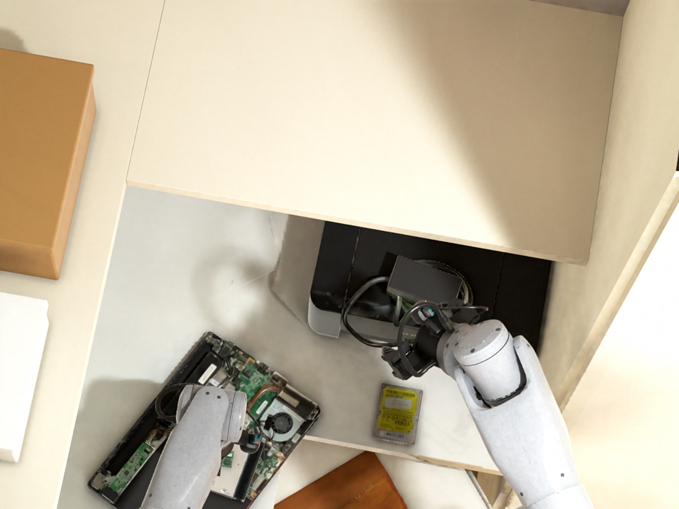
From the viewpoint of this photo, the hard disk at <405, 411> is 3.69 meters away.
Relative to the camera, the point at <42, 154> sits at a depth of 2.94 meters.
The 3D distance between the point at <26, 330> and the hard disk at <405, 411> comes to 0.94 meters.
The camera sees the point at <191, 87> at a depth of 3.15 meters.
